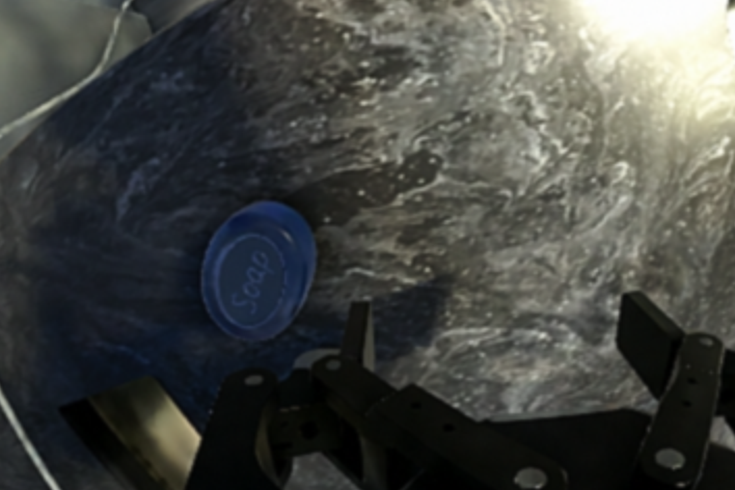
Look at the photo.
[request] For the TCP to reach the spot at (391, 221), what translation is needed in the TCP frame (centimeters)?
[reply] 3.8 centimetres to the left, 0.9 centimetres up and 8.6 centimetres forward, relative to the hand.
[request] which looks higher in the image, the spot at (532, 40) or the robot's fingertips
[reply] The spot at (532, 40) is higher in the image.
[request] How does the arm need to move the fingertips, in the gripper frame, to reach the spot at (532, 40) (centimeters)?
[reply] That's 3.1 centimetres to the right, 10.3 centimetres up and 8.0 centimetres forward.
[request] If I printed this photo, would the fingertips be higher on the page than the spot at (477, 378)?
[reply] Yes.
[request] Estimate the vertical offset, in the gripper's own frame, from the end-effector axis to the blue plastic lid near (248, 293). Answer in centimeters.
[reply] In the gripper's frame, the vertical correction needed to align with the blue plastic lid near (248, 293) is 2.3 centimetres down.
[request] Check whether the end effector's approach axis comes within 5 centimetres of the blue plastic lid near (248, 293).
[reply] no
